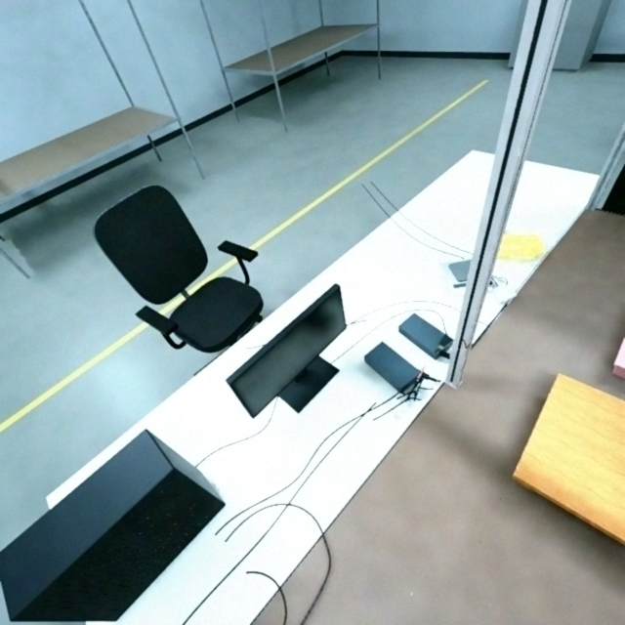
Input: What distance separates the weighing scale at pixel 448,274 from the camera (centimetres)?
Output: 145.1 centimetres
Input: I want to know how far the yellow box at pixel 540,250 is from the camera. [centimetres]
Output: 147.0 centimetres
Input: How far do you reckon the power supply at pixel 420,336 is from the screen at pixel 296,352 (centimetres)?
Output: 47.5 centimetres
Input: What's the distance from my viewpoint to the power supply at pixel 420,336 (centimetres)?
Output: 125.9 centimetres
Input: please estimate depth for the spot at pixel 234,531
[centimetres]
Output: 97.5 centimetres
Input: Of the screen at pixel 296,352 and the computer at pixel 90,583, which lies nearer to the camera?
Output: the computer
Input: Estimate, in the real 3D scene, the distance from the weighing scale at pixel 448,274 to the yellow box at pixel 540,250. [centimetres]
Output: 41.5 centimetres
